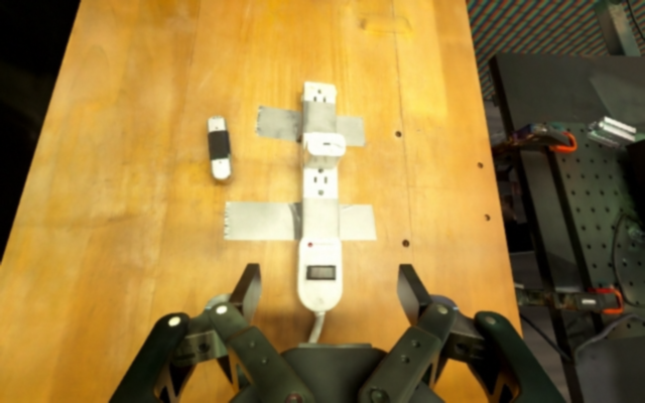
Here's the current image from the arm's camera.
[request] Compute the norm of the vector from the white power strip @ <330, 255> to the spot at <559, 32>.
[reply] 1309mm.
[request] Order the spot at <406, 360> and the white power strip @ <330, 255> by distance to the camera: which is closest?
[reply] The spot at <406, 360>.
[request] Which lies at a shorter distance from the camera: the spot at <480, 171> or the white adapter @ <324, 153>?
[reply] The white adapter @ <324, 153>.
